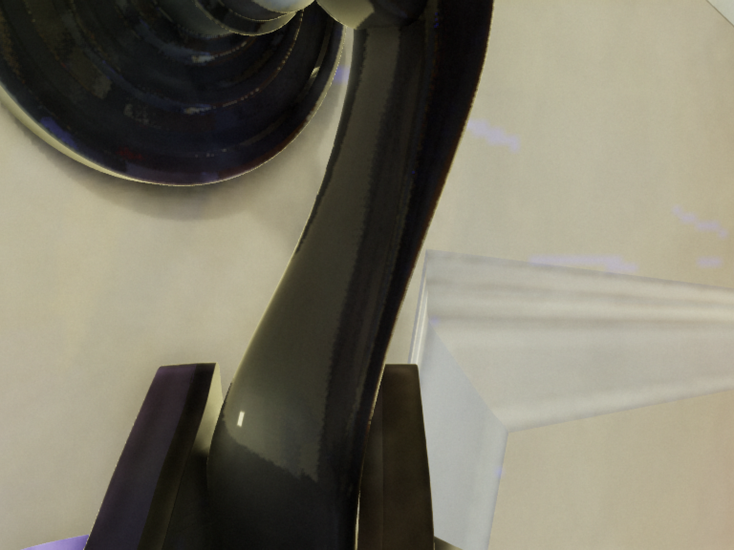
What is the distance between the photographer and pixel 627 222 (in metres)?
0.230

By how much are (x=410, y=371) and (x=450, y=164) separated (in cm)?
2.7

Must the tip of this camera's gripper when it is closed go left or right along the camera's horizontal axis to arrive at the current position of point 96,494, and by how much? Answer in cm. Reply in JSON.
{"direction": "left", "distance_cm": 3.4}

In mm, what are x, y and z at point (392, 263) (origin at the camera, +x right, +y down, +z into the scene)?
(3, -1, 72)

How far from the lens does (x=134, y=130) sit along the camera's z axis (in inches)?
4.03

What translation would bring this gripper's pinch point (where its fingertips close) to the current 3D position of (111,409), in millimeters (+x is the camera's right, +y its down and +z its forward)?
(-32, 1, 18)

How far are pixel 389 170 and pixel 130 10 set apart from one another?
0.159 feet

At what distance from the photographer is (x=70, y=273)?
105 millimetres

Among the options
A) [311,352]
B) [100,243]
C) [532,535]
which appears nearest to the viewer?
[311,352]

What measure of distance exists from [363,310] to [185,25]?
54 mm

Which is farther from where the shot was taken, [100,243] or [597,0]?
[597,0]

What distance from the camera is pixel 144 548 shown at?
2.57 inches

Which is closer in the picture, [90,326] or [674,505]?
[90,326]

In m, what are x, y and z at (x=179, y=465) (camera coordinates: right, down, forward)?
(-0.020, 0.020, 0.074)

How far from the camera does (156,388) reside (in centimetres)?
8.6

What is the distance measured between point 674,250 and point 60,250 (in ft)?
0.739

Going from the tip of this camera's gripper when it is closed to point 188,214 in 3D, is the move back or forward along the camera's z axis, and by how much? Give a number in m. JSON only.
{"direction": "forward", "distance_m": 0.021}

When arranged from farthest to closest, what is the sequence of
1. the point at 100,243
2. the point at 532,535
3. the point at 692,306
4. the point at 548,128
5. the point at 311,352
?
1. the point at 692,306
2. the point at 532,535
3. the point at 548,128
4. the point at 100,243
5. the point at 311,352

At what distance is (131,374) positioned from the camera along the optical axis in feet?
0.377

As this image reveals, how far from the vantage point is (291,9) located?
0.297ft

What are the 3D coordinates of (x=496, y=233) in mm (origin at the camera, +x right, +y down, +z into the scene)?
(33, -11, 180)

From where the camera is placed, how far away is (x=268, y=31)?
97 millimetres

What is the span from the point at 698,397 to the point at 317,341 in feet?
0.930

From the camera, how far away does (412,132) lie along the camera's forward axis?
0.073m

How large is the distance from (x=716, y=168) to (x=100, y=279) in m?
0.251

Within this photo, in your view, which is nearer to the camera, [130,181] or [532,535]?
[130,181]

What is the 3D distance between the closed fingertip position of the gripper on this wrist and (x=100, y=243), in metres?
0.042
